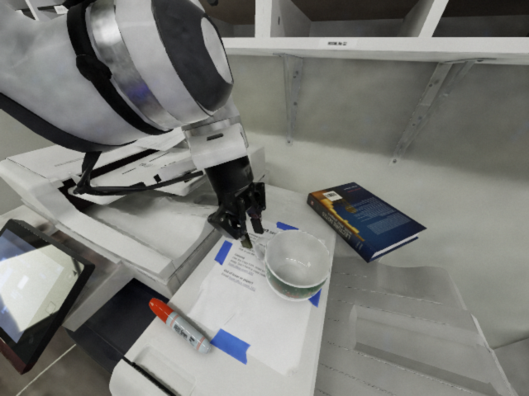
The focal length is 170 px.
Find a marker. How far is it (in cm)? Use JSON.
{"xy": [178, 321], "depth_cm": 28.9}
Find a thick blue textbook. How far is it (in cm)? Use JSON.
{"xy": [342, 208], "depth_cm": 49.9}
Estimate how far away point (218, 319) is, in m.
0.309
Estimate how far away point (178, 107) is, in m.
0.145
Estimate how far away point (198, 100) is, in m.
0.145
